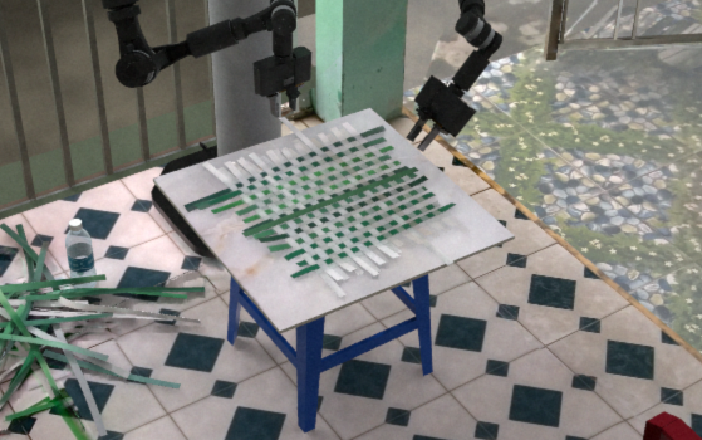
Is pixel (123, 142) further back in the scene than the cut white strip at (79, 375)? Yes
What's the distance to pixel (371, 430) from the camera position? 9.7 feet
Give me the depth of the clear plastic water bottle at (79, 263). 10.7 feet
